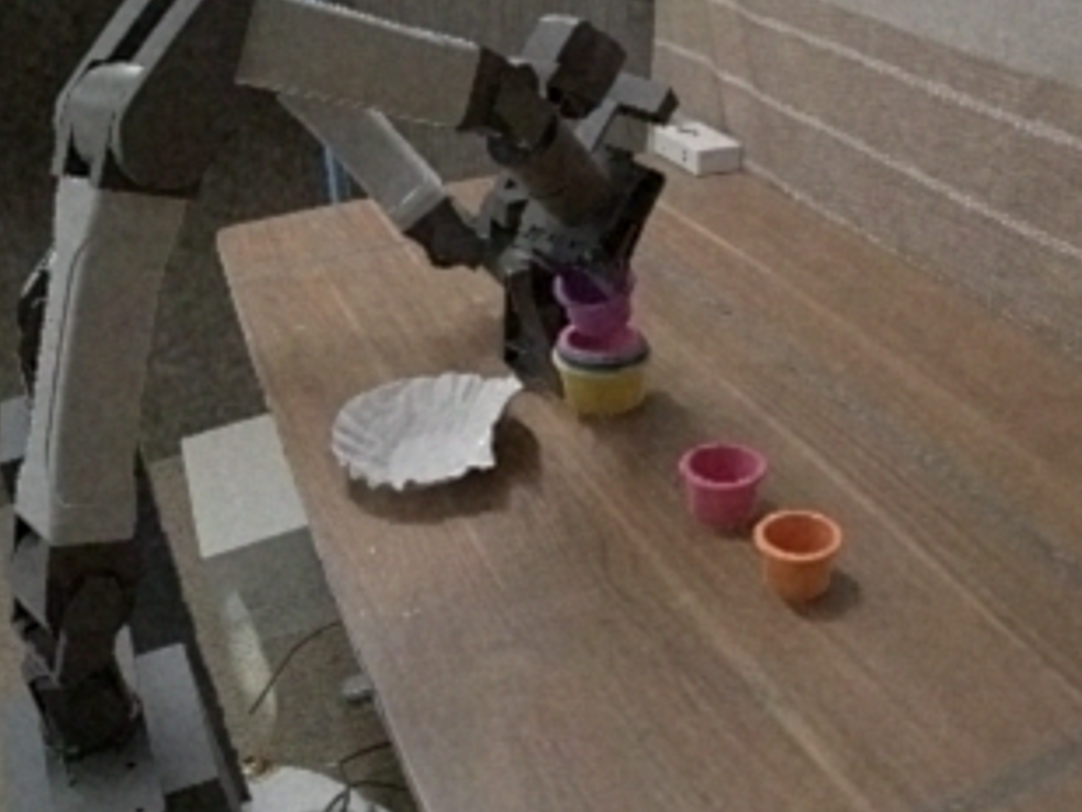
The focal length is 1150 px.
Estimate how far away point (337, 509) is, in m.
0.867
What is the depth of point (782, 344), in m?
1.116
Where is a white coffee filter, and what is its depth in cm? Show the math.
Pixel: (397, 456)
Endpoints: (332, 445), (493, 422)
Span in the image = sqrt((493 - 332)^2 + (445 - 422)^2) = 163 px
Actual span: about 13.7 cm
Depth = focal length * actual span / span in the image = 1150 * 13.7 / 163 = 96.7 cm
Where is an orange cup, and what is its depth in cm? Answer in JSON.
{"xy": [793, 565], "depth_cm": 75.9}
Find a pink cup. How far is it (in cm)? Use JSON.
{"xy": [712, 470], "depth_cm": 87.7}
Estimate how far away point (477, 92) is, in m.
0.687
